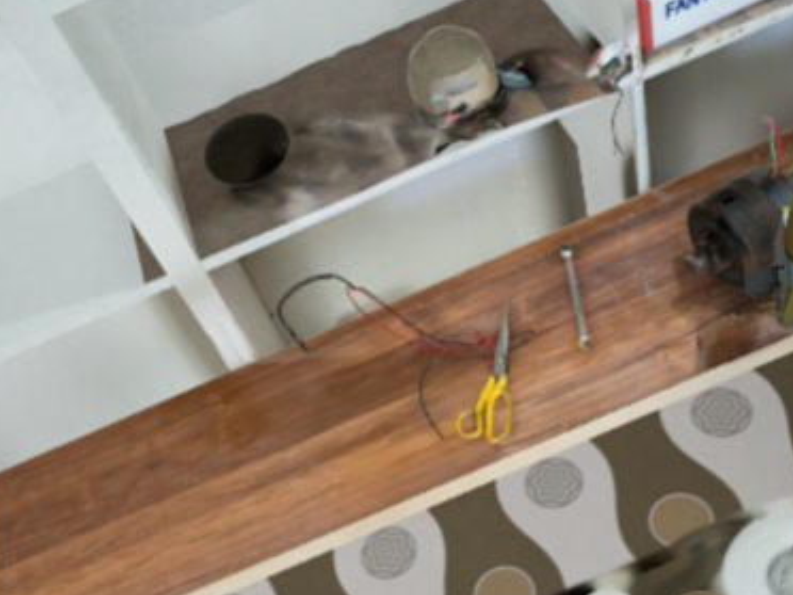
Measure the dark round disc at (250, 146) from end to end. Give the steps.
Real size ≈ 12.1 cm
Endpoints: (207, 168), (287, 128)
Apparent size = √((287 − 207)² + (168 − 128)²) = 89 px
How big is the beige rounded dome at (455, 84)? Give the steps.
Real size ≈ 12.5 cm
Endpoints: (455, 26), (455, 127)
Apparent size = 127 − 26 = 101 px
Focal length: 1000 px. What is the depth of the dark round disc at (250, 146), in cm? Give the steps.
Depth = focal length × real size / apparent size = 1000 × 12.1 / 89 = 136.0 cm
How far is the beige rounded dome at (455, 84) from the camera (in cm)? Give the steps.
Depth = focal length × real size / apparent size = 1000 × 12.5 / 101 = 123.8 cm
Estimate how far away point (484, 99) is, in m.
1.287
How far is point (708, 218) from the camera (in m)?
1.232
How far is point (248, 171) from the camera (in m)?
1.322
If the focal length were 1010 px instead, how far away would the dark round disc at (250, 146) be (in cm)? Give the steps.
Depth = focal length × real size / apparent size = 1010 × 12.1 / 89 = 137.3 cm
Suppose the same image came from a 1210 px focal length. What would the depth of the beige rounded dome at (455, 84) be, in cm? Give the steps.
Depth = focal length × real size / apparent size = 1210 × 12.5 / 101 = 149.8 cm
